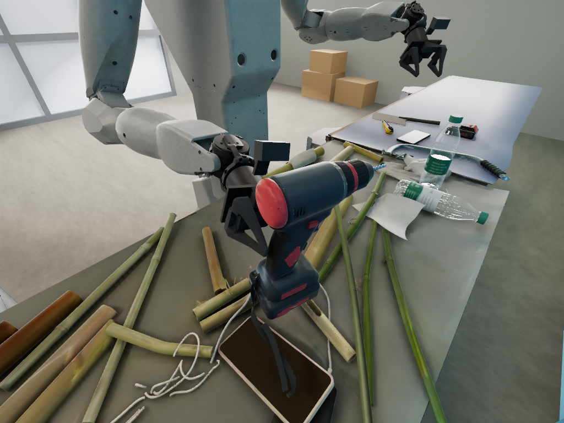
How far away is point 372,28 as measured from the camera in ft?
3.04

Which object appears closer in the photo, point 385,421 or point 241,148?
point 385,421

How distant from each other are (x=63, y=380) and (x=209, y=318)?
8.24 inches

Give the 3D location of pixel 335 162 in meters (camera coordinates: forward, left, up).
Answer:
(0.304, -0.061, 0.056)

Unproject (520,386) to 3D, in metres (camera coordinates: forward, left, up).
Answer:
(1.111, -0.997, -0.734)

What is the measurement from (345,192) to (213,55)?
59.3 cm

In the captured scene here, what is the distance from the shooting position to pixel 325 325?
0.44 metres

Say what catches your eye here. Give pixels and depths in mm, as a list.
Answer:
- cordless drill (301, 212): 273 mm
- thin green bamboo stick (354, 302): 461 mm
- brown bamboo tube (66, 305): 459 mm
- clear water bottle (452, 136): 698 mm
- knotty pale bamboo stick (53, 336): 428 mm

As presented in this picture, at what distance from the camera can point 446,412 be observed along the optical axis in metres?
1.04

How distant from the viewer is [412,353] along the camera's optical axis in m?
0.42

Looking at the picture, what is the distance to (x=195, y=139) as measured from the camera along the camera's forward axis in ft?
1.50

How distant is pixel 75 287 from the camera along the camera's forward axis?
1.711 ft

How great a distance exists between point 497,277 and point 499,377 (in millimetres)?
635

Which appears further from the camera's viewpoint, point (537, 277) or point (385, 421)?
point (537, 277)

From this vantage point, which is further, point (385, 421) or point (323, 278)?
point (323, 278)

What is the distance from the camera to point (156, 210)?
2.07m

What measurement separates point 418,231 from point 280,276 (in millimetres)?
461

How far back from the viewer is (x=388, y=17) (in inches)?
33.99
